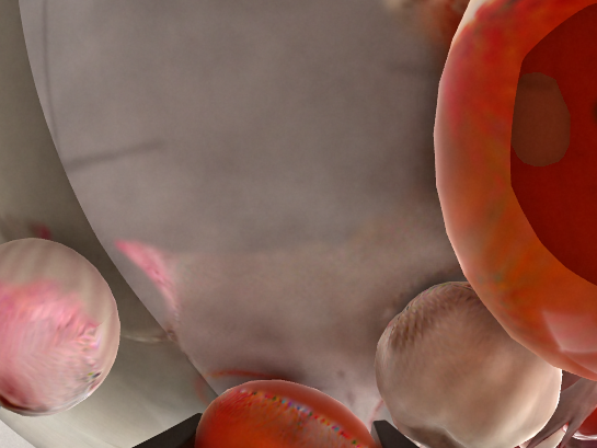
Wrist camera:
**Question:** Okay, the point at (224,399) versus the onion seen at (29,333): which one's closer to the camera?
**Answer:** onion seen at (29,333)

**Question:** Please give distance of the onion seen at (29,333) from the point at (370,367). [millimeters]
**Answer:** 81

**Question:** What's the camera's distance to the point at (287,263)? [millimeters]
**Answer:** 62

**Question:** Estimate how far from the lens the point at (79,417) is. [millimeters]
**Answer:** 162

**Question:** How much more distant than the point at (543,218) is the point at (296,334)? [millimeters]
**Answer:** 30

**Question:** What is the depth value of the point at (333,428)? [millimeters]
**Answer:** 56

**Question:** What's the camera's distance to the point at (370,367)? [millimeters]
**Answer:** 78

